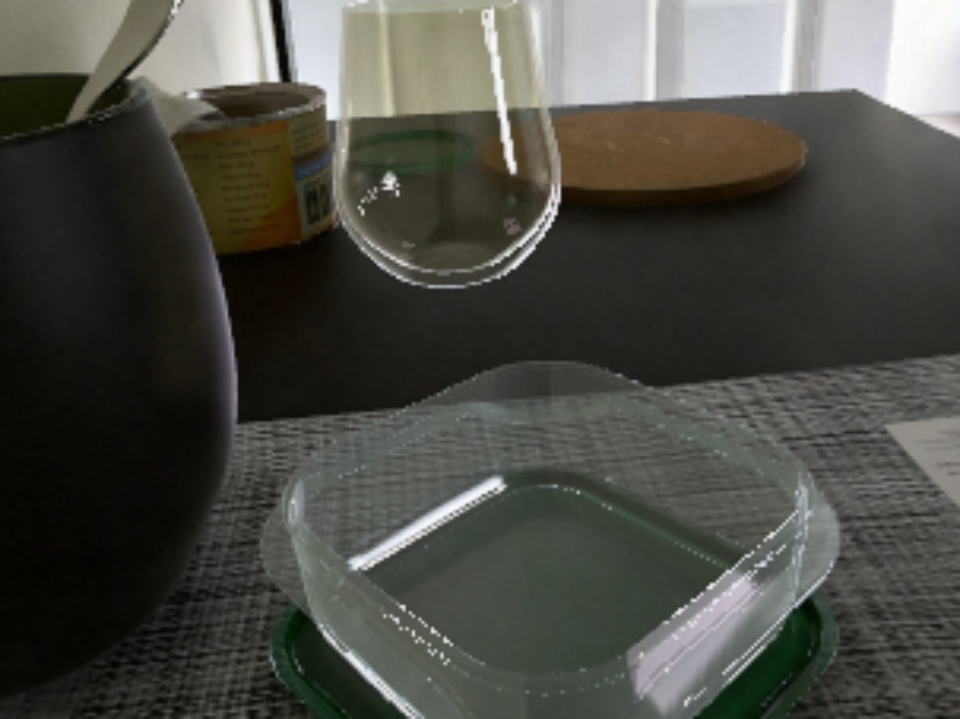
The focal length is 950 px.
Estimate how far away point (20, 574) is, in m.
0.161
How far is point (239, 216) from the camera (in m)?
0.416
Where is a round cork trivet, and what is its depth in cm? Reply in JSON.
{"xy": [663, 144], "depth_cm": 53.6}
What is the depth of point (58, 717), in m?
0.183
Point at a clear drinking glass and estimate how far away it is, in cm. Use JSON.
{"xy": [476, 182], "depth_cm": 33.8}
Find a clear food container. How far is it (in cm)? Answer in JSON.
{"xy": [609, 498], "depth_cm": 22.1}
